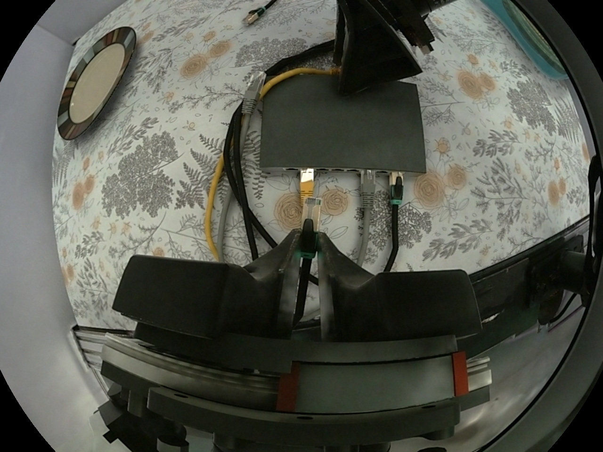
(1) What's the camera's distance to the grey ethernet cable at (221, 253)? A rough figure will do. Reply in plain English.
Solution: It's about 0.22 m away.
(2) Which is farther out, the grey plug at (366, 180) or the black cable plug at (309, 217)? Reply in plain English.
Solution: Looks like the grey plug.
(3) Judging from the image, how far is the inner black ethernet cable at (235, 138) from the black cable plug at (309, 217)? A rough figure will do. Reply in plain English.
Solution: approx 0.11 m
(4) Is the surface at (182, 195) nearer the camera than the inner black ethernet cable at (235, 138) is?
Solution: no
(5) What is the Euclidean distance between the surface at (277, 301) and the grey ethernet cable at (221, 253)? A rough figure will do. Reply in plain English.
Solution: Just about 0.17 m.
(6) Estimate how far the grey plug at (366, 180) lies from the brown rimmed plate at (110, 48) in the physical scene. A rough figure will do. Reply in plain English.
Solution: Looks like 0.50 m.
